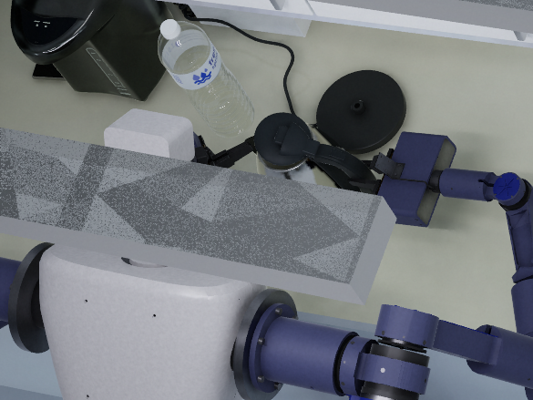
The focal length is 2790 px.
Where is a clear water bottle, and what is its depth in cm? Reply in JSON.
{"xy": [199, 76], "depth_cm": 464.9}
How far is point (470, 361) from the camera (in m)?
4.054
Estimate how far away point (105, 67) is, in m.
4.839
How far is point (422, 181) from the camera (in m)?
4.423
